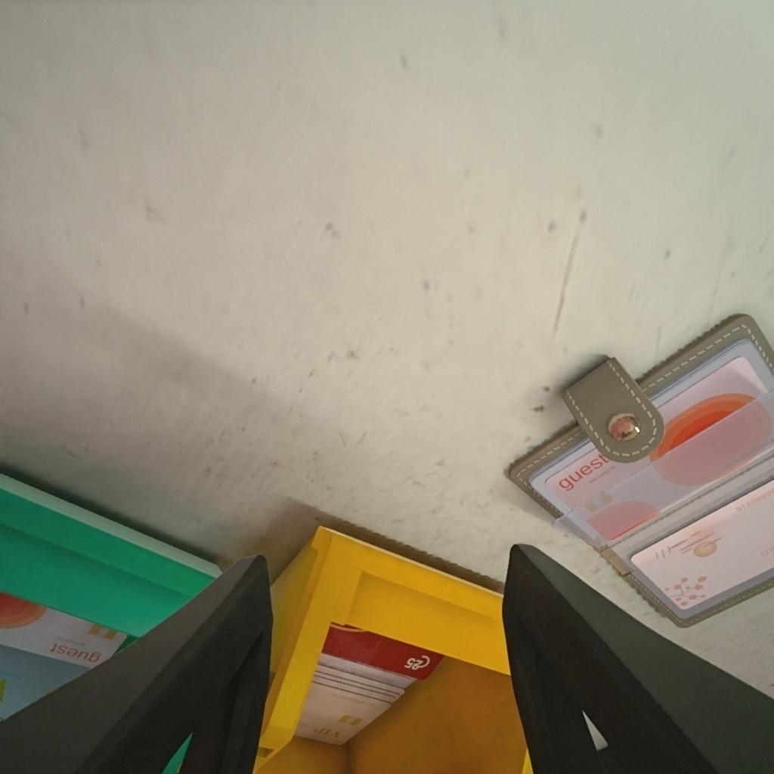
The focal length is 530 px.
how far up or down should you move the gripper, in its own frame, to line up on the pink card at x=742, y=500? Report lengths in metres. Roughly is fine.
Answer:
0.06 metres down.
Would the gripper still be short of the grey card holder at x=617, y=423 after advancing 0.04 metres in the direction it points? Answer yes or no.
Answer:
Yes.
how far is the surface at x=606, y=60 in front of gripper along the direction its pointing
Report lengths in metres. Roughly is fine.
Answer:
0.08 metres.
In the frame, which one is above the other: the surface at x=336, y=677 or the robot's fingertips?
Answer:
The robot's fingertips.
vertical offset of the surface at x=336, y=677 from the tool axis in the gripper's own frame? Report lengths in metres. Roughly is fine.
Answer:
0.16 metres down.
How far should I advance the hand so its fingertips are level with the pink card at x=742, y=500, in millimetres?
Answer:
117 millimetres.
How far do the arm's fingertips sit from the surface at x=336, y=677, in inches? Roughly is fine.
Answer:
8 inches.
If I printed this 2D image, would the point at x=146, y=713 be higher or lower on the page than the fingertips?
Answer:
Lower.
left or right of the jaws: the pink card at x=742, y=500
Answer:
Right.
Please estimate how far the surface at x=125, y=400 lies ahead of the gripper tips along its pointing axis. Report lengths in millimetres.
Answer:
94 millimetres.
